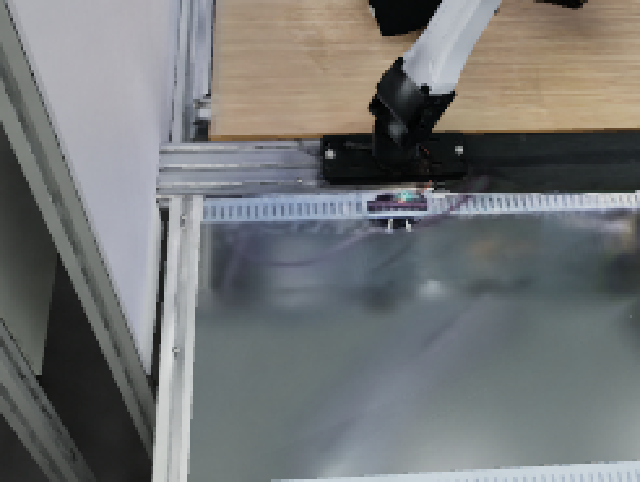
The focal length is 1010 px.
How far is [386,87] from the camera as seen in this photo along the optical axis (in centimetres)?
126.2

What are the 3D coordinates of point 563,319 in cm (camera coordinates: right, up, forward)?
(30.6, -9.8, 125.2)

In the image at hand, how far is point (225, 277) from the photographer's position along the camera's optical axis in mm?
1292

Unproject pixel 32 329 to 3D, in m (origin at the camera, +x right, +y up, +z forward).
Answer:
(-0.346, -0.106, 1.270)

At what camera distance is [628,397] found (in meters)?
1.197

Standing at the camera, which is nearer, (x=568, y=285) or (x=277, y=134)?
(x=568, y=285)

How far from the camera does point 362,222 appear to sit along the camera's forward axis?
1.330m

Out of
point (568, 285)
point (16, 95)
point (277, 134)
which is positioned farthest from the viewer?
point (277, 134)

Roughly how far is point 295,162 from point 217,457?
0.415 meters

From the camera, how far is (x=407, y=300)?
127.0 centimetres

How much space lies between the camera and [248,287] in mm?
1284

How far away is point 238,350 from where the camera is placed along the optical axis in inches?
48.83

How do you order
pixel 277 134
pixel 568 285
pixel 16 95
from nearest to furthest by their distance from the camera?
pixel 16 95, pixel 568 285, pixel 277 134

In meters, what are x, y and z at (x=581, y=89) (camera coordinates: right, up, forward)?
(0.384, 0.221, 1.442)

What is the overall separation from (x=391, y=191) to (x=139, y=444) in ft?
2.892

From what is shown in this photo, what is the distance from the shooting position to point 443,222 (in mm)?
1328

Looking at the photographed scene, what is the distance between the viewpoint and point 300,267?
1.298m

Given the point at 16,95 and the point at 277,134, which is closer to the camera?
the point at 16,95

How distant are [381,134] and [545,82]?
310 millimetres

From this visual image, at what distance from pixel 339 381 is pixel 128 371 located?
29.1cm

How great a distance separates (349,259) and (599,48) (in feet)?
1.735

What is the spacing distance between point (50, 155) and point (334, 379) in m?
0.467
